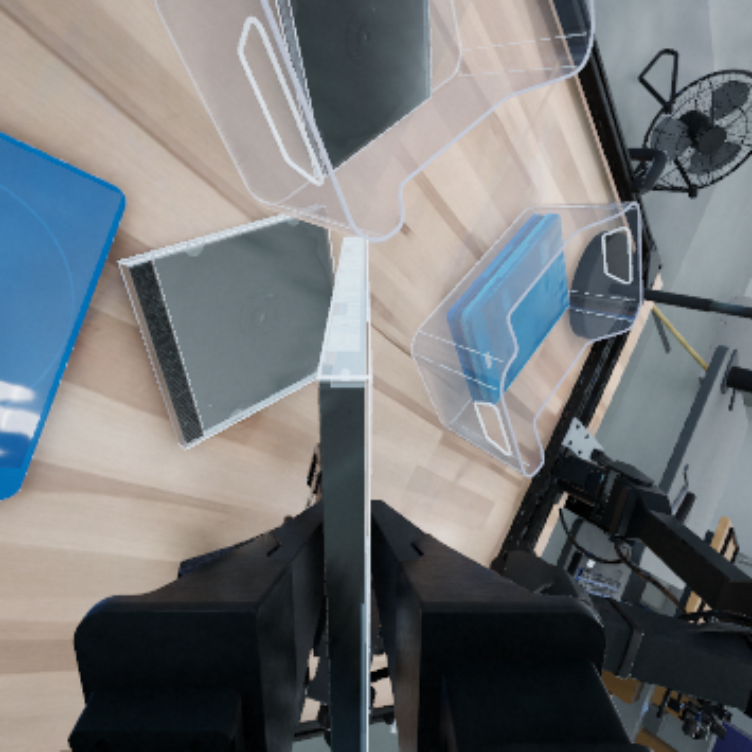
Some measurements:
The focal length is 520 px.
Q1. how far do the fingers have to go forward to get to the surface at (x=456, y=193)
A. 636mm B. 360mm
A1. B

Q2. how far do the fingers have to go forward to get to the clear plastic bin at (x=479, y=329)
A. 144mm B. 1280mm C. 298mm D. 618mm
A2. C

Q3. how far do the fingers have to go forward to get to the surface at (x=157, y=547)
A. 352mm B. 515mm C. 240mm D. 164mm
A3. D

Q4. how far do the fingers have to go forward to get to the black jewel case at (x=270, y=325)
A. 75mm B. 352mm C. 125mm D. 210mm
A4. D

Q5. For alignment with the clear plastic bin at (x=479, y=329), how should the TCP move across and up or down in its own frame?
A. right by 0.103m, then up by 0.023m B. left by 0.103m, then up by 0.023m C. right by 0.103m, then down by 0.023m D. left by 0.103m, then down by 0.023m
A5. C

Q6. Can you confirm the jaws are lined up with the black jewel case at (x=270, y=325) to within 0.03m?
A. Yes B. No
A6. B

